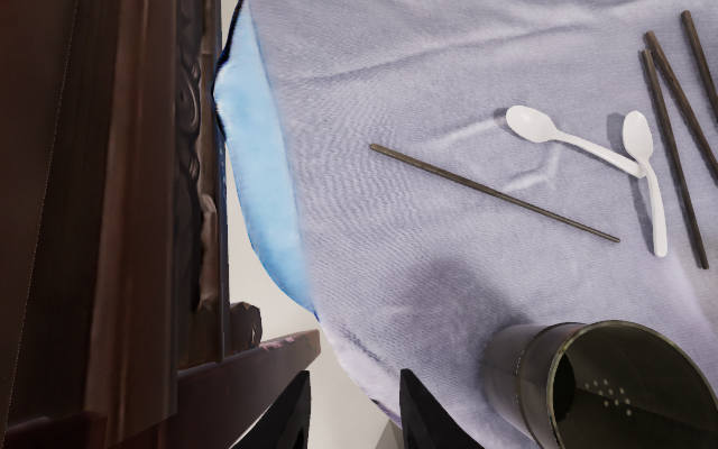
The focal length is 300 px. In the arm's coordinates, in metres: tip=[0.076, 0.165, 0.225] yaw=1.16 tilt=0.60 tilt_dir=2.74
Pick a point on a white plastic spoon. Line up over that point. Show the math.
White plastic spoon: pixel (642, 144)
Spot straight below the gripper: (356, 343)
Gap right in the picture ~ 0.295 m
Gap up in the picture ~ 0.185 m
Picture right, in the arm's axes = (cos(yaw), sin(yaw)) = (cos(1.16), sin(1.16)) = (0.399, 0.917)
Picture up, in the arm's axes = (-sin(yaw), cos(yaw)) = (-0.917, 0.399)
Move = gap right * picture right + gap up * picture up = 0.295 * (0.399, 0.917) + 0.185 * (-0.917, 0.399) = (-0.052, 0.344) m
New position = tip + move = (0.076, 0.165) + (-0.052, 0.344) = (0.024, 0.509) m
Length of the move = sqrt((-0.052)**2 + 0.344**2) = 0.348 m
Lined up to begin with (within 0.02 m)? 0.348 >= 0.02, so no
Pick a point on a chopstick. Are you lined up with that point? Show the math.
Chopstick: pixel (707, 150)
Spot straight below the gripper: (356, 343)
Gap right in the picture ~ 0.358 m
Gap up in the picture ~ 0.175 m
Picture right, in the arm's axes = (cos(yaw), sin(yaw)) = (cos(1.16), sin(1.16)) = (0.399, 0.917)
Picture up, in the arm's axes = (-sin(yaw), cos(yaw)) = (-0.917, 0.399)
Move = gap right * picture right + gap up * picture up = 0.358 * (0.399, 0.917) + 0.175 * (-0.917, 0.399) = (-0.018, 0.398) m
New position = tip + move = (0.076, 0.165) + (-0.018, 0.398) = (0.058, 0.563) m
Length of the move = sqrt((-0.018)**2 + 0.398**2) = 0.398 m
Lined up (within 0.02 m)? 0.398 >= 0.02, so no
